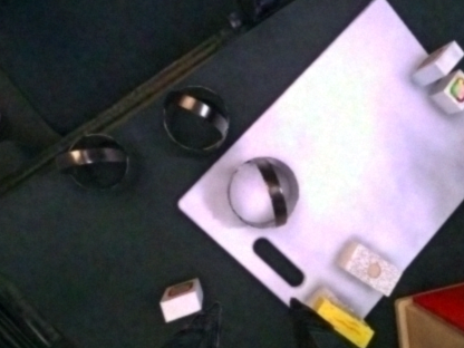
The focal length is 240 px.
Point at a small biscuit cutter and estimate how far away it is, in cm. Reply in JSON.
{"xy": [74, 161], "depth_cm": 19.5}
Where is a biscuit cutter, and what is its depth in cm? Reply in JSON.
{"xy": [196, 106], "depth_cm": 20.5}
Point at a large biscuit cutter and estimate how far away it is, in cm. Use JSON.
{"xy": [290, 206], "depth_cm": 27.4}
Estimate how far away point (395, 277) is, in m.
0.30
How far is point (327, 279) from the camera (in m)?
0.31
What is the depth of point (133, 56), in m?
0.42
